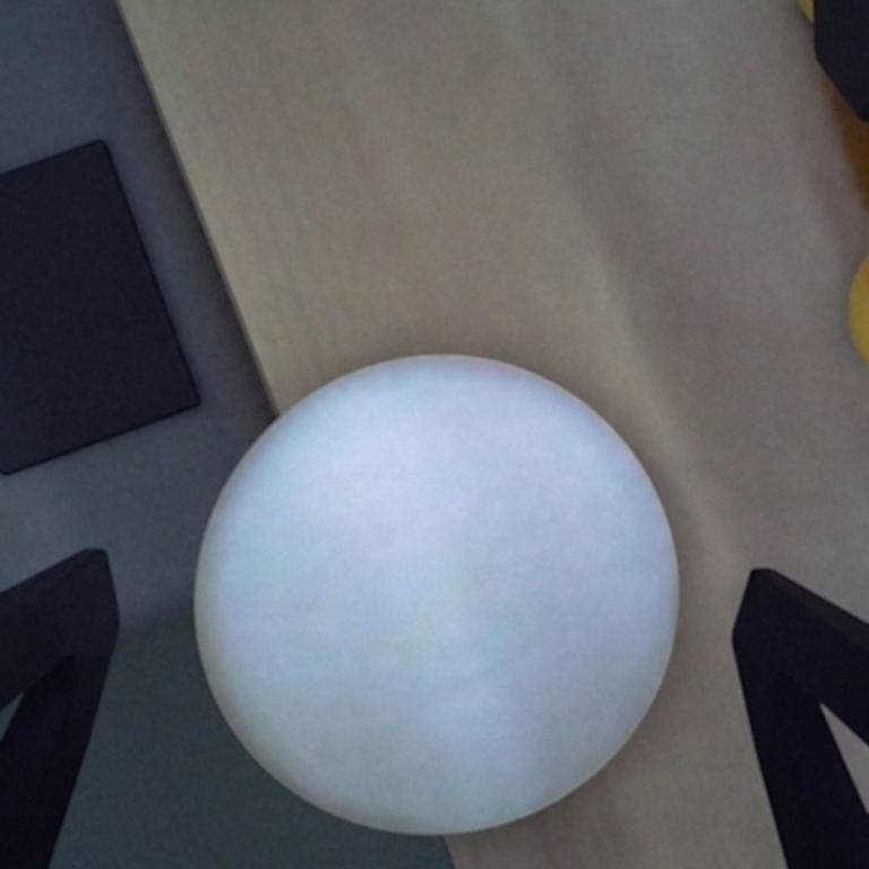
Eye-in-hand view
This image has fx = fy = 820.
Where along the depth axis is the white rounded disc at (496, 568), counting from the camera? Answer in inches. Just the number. 4.1
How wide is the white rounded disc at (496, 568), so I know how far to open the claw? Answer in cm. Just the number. 6.3
